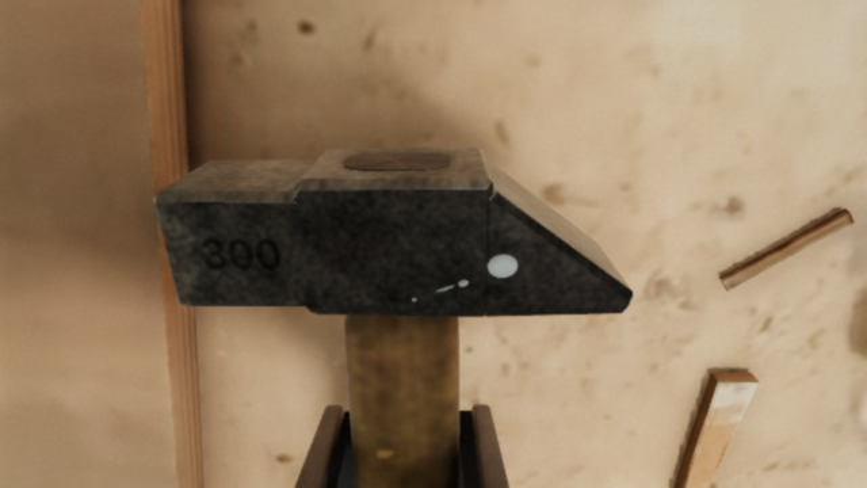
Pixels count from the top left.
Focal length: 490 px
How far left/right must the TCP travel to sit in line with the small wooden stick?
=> Right 0.096m.
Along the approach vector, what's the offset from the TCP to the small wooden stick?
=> 0.039m.
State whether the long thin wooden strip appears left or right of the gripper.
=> Right.
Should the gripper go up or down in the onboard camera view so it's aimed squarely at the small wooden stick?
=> Up.
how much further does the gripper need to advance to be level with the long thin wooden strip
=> 0.037m.
